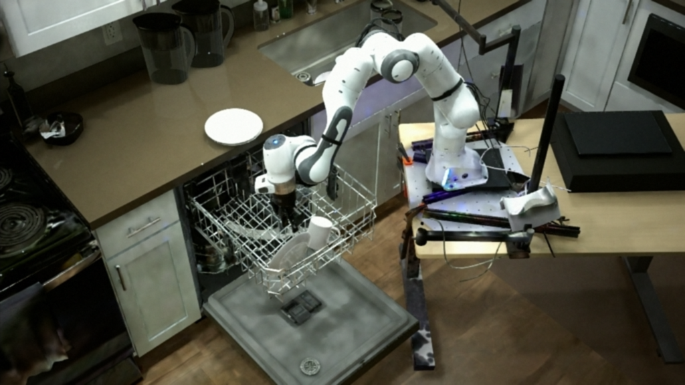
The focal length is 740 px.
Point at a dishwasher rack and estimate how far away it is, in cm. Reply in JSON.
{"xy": [240, 176], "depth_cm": 284.7}
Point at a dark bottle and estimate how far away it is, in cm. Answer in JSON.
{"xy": [15, 91], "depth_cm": 257.9}
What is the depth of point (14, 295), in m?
2.216
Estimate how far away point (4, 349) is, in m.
2.264
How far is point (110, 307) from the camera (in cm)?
260.1
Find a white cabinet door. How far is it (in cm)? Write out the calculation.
Pixel: (168, 289)
Opposite edges: (119, 302), (192, 276)
Size in pixels = √((192 − 119)² + (302 − 276)²) = 77 px
Physical size ≈ 30.7 cm
Distance = focal length × physical size / size in pixels = 740 × 30.7 / 77 = 295.0 cm
